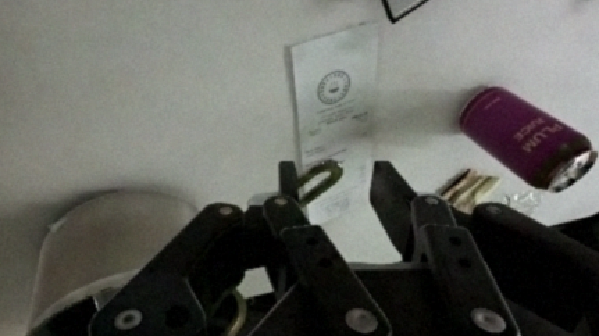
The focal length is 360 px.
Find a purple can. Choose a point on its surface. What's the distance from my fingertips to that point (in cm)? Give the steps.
Where the fingertips would meet: pixel (331, 177), depth ~ 16.9 cm
Purple can: pixel (570, 156), depth ~ 33.2 cm
Ahead = object depth - fingertip depth = 33.2 - 16.9 = 16.3 cm
Right of the fingertips ~ 24.5 cm
Down from the fingertips ~ -1.7 cm
Distance = sqrt(ahead**2 + right**2 + down**2) = sqrt(16.3**2 + 24.5**2 + (-1.7)**2) = 29.5 cm
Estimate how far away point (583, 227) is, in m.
1.508
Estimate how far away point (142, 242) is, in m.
0.270
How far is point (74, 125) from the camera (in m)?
0.265
